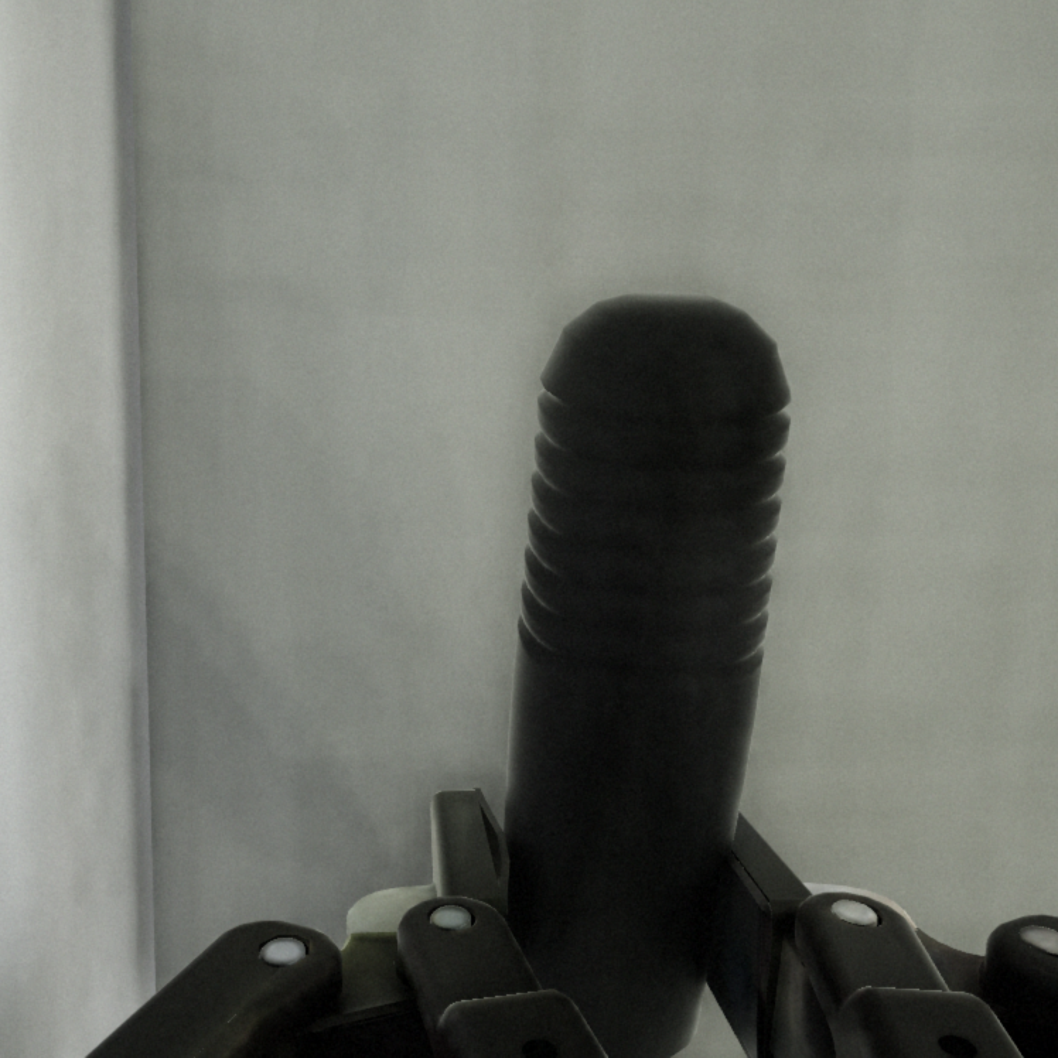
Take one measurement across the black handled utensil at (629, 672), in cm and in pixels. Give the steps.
Physical size ≈ 3.0 cm
Edge pixels: (513, 661), (759, 686)
Apparent size = √((759 - 513)² + (686 - 661)²) = 247 px
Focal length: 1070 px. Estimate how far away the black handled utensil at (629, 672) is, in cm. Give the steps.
Depth = focal length × physical size / apparent size = 1070 × 3.0 / 247 = 13.0 cm
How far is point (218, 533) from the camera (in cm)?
17.6
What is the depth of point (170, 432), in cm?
17.4
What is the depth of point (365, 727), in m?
0.18
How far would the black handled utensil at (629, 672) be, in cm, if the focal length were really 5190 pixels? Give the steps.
Depth = focal length × physical size / apparent size = 5190 × 3.0 / 247 = 63.0 cm
